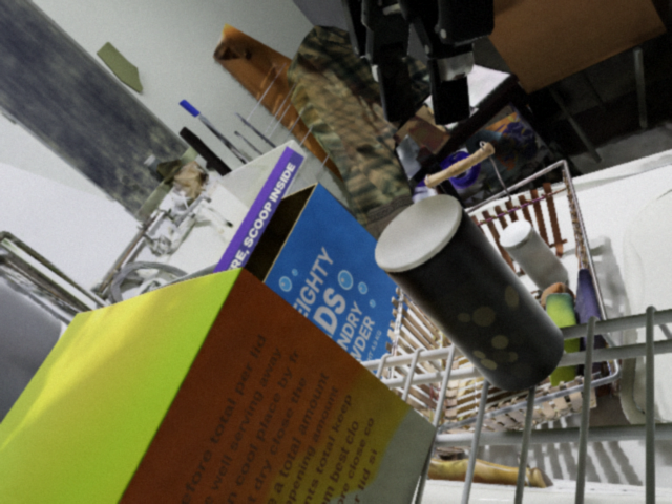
<question>Guess how far the brown slatted basket seen at (584, 249) is from the lens. I need it in centimeters.</question>
<answer>61.4 cm</answer>
<question>ok so the small black can seen at (423, 256) and the spot at pixel (288, 263), which one is further away from the camera in this shot</question>
<answer>the spot at pixel (288, 263)</answer>
<question>Check which of the spot at pixel (371, 293) and the spot at pixel (658, 261) is farther from the camera.</question>
<answer>the spot at pixel (371, 293)</answer>
